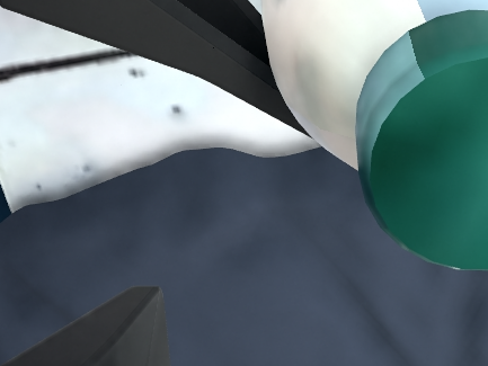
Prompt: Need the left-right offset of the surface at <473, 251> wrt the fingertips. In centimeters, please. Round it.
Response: 1 centimetre to the right

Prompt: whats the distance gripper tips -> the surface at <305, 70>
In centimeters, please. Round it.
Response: around 7 centimetres

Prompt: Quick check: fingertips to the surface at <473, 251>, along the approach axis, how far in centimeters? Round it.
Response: around 4 centimetres

